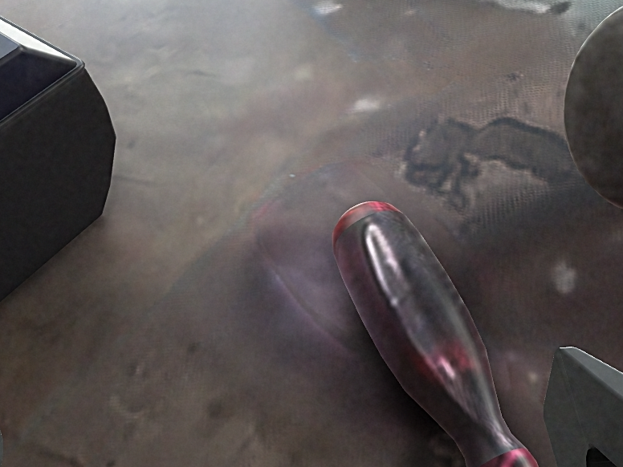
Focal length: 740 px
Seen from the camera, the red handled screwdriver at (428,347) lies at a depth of 23.3 centimetres.
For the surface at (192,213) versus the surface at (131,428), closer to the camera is the surface at (131,428).
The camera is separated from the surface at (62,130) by 26.6 centimetres.
